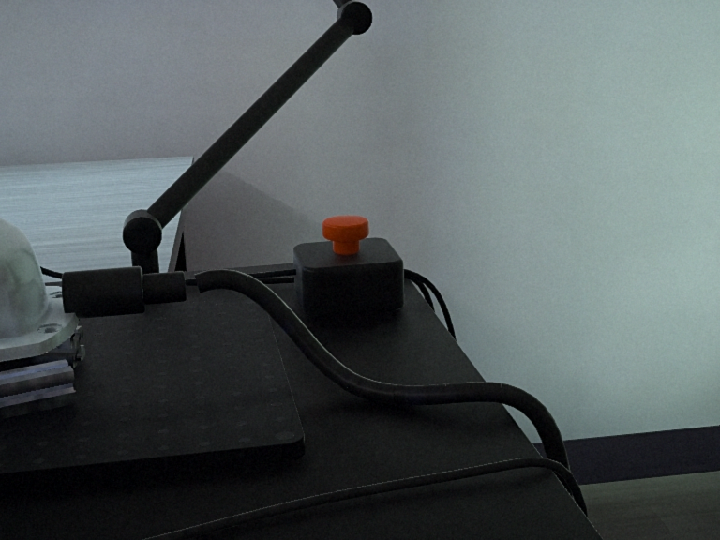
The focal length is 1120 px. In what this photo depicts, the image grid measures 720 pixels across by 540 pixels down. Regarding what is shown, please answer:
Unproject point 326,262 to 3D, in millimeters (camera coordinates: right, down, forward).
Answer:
(-29, -7, 973)

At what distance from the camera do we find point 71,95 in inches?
74.99

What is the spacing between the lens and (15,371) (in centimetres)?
76.1

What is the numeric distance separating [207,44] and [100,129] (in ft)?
0.774

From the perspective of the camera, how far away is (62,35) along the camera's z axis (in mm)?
1875

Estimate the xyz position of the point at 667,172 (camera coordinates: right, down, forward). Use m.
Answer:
(0.578, -0.184, 2.103)

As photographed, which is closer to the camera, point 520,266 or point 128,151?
point 128,151

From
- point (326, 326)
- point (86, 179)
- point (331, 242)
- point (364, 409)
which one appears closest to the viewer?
point (364, 409)

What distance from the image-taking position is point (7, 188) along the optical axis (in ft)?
5.608

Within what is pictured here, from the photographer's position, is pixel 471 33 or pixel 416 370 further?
pixel 471 33

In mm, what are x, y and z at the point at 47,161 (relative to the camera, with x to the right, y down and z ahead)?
(-540, -187, 1930)

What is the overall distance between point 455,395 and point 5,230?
1.075 feet

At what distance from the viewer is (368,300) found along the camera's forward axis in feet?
3.182

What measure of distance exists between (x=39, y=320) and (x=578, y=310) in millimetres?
1536

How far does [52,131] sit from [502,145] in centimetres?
79.7

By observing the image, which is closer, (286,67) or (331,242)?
(331,242)

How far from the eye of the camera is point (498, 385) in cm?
76.5

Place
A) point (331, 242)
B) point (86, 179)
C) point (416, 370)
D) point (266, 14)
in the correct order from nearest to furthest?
point (416, 370) < point (331, 242) < point (86, 179) < point (266, 14)

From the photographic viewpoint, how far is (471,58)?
198.9 cm

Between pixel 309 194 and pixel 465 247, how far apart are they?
1.020ft

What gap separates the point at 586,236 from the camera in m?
2.116

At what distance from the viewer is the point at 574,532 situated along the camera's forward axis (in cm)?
61.5

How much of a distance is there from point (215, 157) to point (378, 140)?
942 millimetres
